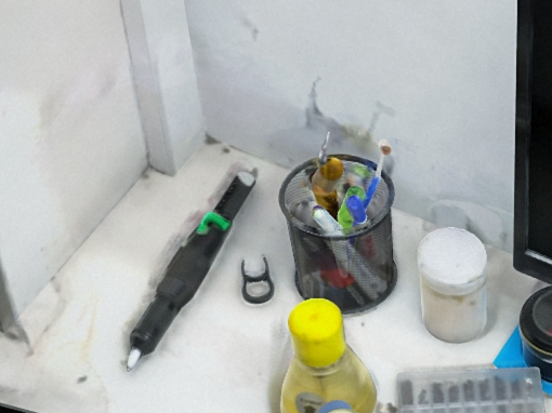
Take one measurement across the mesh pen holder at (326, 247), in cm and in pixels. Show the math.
True size ≈ 8.2 cm
Opposite edges: (288, 225), (391, 221)
Size in the image = √((391 − 288)² + (225 − 221)²) = 103 px
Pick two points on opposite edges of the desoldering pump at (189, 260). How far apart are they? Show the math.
True size ≈ 3.1 cm
Opposite edges: (175, 252), (208, 272)
Size in the image = √((208 − 175)² + (272 − 252)²) = 39 px
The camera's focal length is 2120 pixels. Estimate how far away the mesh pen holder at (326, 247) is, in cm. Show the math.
Depth = focal length × true size / size in the image = 2120 × 8.2 / 103 = 168.8 cm
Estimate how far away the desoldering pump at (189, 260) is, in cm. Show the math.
Depth = focal length × true size / size in the image = 2120 × 3.1 / 39 = 168.5 cm
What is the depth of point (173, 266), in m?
1.73
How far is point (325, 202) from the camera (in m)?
1.69
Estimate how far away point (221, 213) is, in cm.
176.8
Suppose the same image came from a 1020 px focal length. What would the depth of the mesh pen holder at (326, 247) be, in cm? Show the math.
Depth = focal length × true size / size in the image = 1020 × 8.2 / 103 = 81.2 cm
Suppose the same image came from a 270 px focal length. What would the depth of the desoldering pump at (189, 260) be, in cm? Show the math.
Depth = focal length × true size / size in the image = 270 × 3.1 / 39 = 21.5 cm
